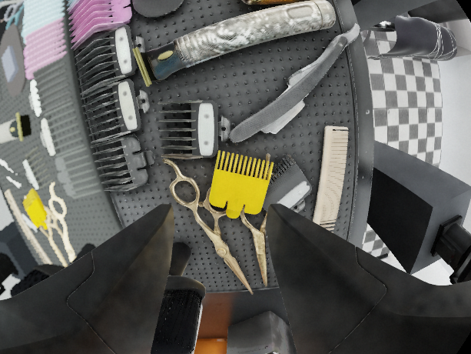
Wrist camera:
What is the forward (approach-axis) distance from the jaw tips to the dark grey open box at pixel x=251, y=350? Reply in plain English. 4.2 cm from the fingertips.
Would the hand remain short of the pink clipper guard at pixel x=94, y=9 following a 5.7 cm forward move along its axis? Yep
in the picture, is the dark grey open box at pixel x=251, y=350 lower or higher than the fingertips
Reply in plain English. The dark grey open box at pixel x=251, y=350 is lower in the picture.
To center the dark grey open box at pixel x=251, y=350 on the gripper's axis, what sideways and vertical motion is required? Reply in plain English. Move the gripper 5.4 cm right and 25.7 cm down.
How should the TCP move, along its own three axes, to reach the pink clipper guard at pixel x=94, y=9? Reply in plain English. The hand-frame displacement from the fingertips to the pink clipper guard at pixel x=94, y=9 is 10.5 cm left, 13.0 cm up and 11.2 cm forward.
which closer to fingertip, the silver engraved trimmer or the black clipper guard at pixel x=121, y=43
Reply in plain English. The silver engraved trimmer, it's closer.
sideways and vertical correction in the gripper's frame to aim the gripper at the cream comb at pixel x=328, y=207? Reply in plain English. In the gripper's frame, pointing the fingers straight at the cream comb at pixel x=328, y=207 calls for a shift of 11.1 cm right and 5.5 cm down.
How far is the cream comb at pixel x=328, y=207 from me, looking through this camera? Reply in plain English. Looks like 17.8 cm.
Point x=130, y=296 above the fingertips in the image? Nope.
